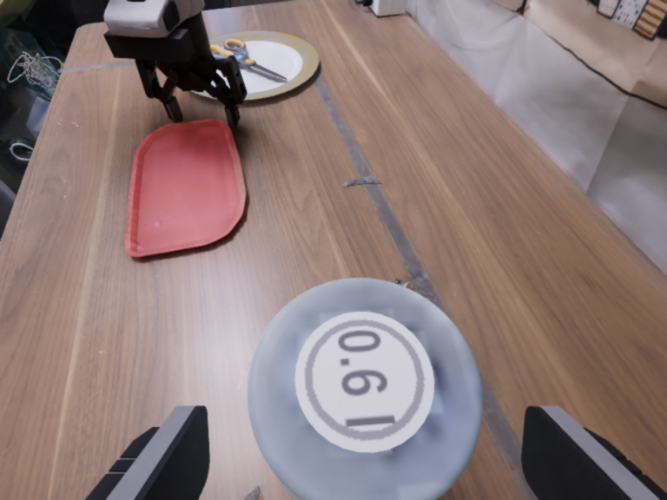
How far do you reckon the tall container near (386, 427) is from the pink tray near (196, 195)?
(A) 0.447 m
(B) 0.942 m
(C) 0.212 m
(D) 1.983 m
(A) 0.447 m
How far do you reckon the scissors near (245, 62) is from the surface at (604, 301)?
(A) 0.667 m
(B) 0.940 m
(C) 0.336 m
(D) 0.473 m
(A) 0.667 m
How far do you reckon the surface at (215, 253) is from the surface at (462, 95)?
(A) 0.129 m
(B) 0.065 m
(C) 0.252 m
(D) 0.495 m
(D) 0.495 m
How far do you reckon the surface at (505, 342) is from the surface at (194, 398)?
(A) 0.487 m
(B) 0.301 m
(B) 0.301 m
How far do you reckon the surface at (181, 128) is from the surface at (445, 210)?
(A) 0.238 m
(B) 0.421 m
(B) 0.421 m
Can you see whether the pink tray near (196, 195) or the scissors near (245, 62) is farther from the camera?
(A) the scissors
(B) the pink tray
(A) the scissors
